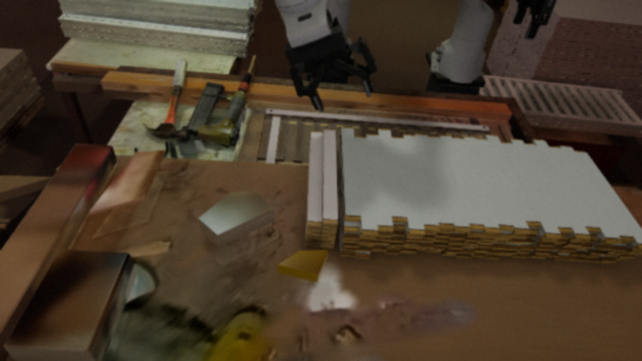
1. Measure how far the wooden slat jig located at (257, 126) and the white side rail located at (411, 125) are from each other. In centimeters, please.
45.6
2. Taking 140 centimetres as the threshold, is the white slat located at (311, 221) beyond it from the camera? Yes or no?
no
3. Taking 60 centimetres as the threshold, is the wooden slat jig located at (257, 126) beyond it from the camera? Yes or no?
yes
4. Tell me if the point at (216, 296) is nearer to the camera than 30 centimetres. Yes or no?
no
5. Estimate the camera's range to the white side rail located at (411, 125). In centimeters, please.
125.8
